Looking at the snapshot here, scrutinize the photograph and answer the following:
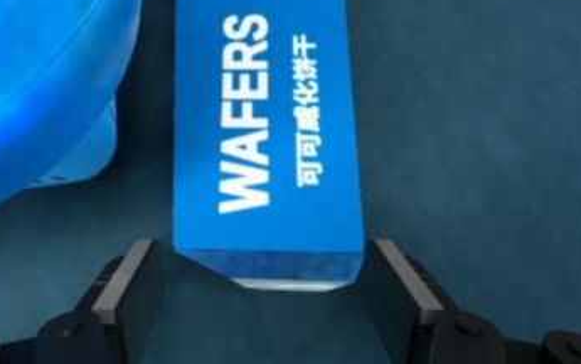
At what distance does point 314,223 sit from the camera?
0.087m

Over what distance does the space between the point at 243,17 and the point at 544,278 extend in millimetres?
139

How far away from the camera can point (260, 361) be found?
125 mm

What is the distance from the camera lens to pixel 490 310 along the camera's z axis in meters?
0.139

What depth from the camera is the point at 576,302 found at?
0.143 m

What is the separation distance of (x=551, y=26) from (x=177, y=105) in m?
0.173

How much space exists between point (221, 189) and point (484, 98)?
127 mm

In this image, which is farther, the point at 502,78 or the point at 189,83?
the point at 502,78

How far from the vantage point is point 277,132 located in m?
0.094

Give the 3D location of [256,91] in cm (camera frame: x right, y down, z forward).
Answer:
(-0.9, -2.4, 9.7)

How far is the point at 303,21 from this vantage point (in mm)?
104

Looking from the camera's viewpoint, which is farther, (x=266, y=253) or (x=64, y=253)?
(x=64, y=253)

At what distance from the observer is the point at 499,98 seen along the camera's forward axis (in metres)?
0.165

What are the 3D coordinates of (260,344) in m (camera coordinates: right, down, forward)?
(-0.011, 0.056, 0.126)

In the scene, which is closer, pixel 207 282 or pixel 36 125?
pixel 36 125

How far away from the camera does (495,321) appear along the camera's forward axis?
0.453 feet

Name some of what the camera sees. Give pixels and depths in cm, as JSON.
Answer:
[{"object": "blue wafer box", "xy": [245, 192], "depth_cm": 8.9}]
